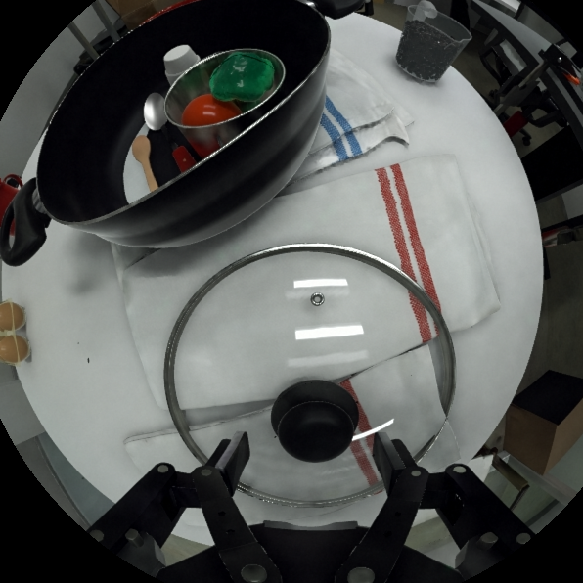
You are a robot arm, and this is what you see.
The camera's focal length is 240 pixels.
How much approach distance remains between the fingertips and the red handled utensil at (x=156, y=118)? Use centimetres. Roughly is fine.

4

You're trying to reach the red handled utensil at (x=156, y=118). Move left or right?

left

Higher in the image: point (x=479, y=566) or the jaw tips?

the jaw tips

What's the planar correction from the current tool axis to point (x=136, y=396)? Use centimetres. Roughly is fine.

left by 17; down by 2

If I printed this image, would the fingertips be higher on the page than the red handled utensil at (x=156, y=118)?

no

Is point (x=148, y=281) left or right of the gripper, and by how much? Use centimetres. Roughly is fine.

left by 14

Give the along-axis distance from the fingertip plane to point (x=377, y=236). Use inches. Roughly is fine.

2

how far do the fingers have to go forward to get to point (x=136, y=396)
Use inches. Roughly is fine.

2

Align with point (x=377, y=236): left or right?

right

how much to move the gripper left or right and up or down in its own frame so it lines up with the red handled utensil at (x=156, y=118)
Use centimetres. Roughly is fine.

left by 17; up by 27

